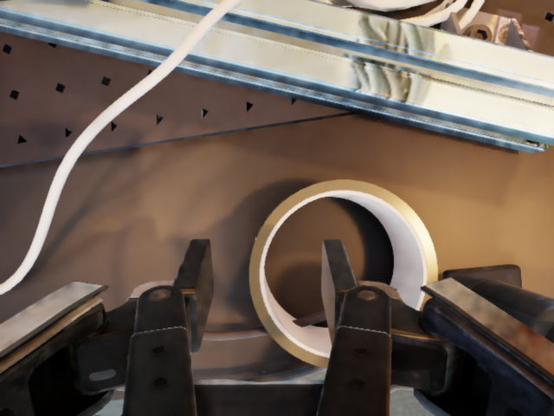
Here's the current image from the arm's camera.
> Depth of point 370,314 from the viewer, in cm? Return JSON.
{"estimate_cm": 10.5}
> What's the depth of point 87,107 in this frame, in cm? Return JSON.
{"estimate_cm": 24.5}
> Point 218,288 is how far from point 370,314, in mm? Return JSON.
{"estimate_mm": 161}
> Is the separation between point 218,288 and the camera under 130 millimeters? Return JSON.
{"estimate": false}
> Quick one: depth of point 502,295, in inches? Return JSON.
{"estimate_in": 8.8}
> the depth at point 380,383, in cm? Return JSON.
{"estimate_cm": 7.7}
